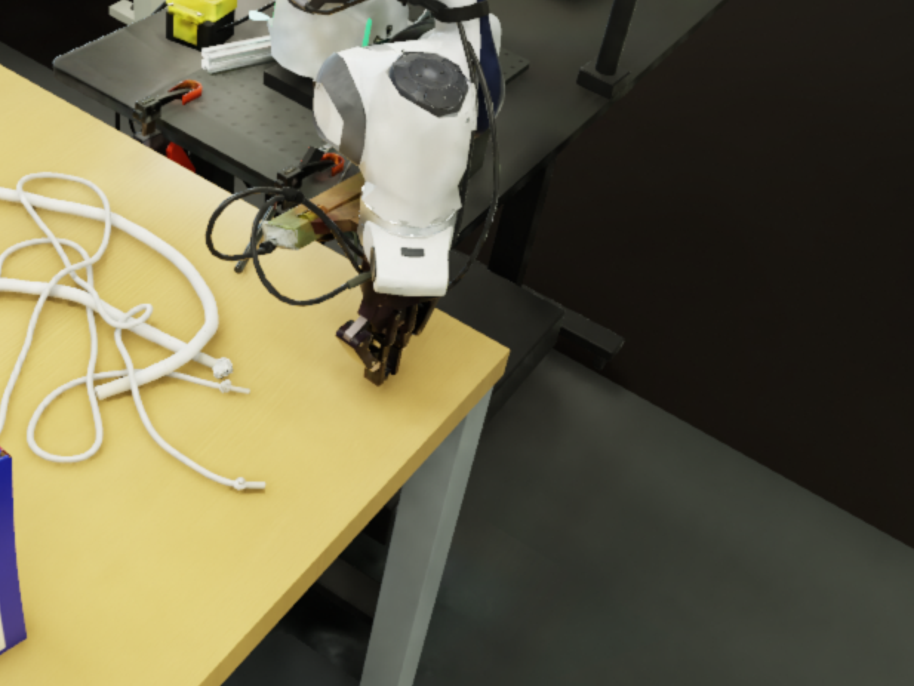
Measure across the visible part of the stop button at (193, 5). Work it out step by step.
Real size: about 9.2 cm
Edges: (169, 5), (237, 5)
Size in pixels = 237 - 169 = 68 px
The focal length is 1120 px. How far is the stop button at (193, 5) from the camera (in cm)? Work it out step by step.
Distance = focal length * real size / size in pixels = 1120 * 9.2 / 68 = 151.5 cm
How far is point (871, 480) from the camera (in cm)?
257.6
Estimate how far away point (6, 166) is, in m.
1.316
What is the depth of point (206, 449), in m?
1.062
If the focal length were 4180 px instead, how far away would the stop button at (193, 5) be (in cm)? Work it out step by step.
Distance = focal length * real size / size in pixels = 4180 * 9.2 / 68 = 565.5 cm
